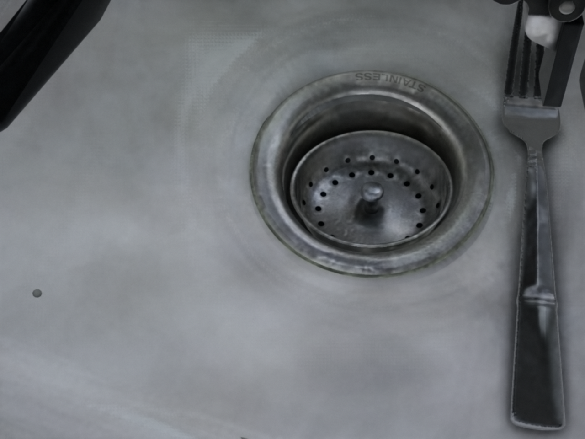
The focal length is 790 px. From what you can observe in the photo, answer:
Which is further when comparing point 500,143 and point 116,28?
point 116,28

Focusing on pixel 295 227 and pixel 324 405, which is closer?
pixel 324 405

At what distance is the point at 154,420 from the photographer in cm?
32.0

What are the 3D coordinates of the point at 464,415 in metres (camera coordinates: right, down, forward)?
(0.068, 0.078, 0.317)

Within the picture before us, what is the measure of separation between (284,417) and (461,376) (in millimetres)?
74

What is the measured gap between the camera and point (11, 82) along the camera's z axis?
0.304 ft

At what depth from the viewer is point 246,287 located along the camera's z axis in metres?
0.348

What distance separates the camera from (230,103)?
391 mm

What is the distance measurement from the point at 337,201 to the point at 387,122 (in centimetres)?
5.1

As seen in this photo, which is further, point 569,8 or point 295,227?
point 295,227

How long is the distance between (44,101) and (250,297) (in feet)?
0.478

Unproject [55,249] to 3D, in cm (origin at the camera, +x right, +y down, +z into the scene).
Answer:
(-10.6, 1.4, 35.6)

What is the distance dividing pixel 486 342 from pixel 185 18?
0.728ft

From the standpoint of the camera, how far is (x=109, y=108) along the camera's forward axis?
15.30 inches

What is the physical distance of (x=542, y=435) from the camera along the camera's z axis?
311 millimetres

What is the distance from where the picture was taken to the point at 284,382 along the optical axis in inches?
12.92

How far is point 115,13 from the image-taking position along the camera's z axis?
0.414m

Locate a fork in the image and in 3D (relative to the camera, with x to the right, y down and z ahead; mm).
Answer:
(536, 350), at (99, 53, 321)
